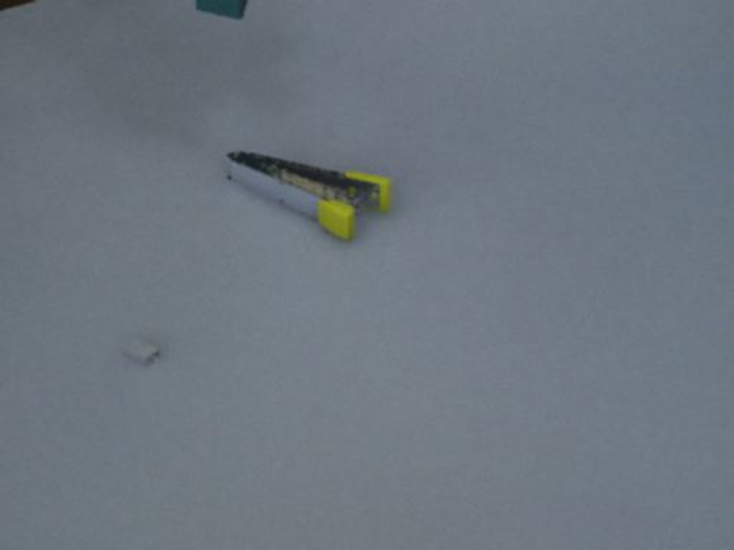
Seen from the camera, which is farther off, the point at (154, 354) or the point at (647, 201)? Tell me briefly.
Farther: the point at (647, 201)

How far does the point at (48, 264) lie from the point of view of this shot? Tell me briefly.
Depth: 26.2 inches.

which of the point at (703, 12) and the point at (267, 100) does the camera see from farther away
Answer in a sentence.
It would be the point at (703, 12).

